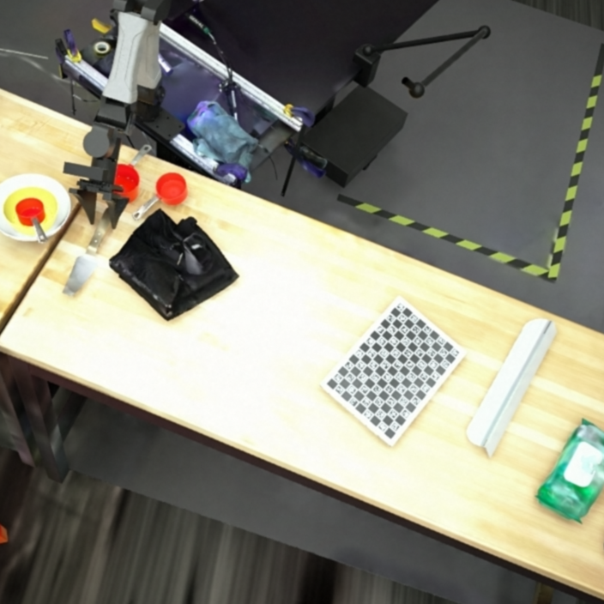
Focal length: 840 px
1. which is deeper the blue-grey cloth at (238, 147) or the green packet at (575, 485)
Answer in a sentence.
Of the blue-grey cloth at (238, 147) and the green packet at (575, 485), the more distant from the viewpoint is the blue-grey cloth.
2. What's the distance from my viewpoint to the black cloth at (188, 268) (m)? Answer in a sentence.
The photo places the black cloth at (188, 268) at a depth of 1.9 m.
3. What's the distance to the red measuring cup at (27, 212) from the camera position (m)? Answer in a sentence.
The depth of the red measuring cup at (27, 212) is 1.9 m.
